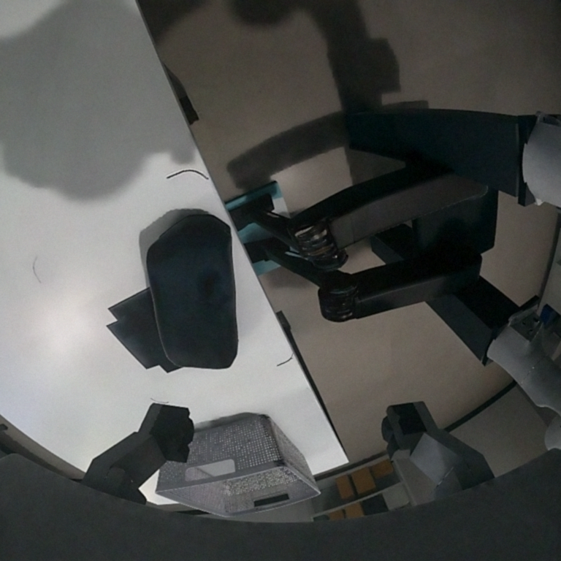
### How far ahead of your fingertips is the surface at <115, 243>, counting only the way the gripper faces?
0.206 metres.

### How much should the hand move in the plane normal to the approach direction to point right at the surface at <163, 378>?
0.195 metres to the left and 0.215 metres down.

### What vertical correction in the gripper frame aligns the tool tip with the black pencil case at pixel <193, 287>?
0.019 metres down.

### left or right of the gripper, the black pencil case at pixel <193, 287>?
Left.

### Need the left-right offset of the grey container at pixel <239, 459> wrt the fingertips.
0.079 metres to the left.

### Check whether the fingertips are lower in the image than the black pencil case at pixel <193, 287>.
Yes.

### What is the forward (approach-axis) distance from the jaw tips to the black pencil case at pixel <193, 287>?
0.172 metres.

